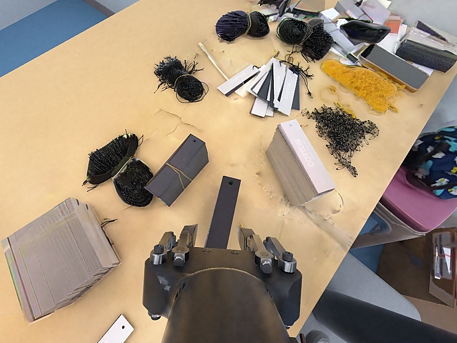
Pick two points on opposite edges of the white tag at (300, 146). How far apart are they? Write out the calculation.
Physical size ≈ 12.5 cm
Edges: (286, 121), (327, 190)
Size in pixels = √((327 - 286)² + (190 - 121)²) = 80 px
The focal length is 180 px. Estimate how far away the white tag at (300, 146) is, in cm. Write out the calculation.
Depth = focal length · physical size / size in pixels = 180 · 12.5 / 80 = 28.1 cm
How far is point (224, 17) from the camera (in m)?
0.553
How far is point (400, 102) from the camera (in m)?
0.459
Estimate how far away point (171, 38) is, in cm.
55.8
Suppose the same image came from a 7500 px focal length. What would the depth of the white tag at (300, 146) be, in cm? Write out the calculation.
Depth = focal length · physical size / size in pixels = 7500 · 12.5 / 80 = 1171.9 cm
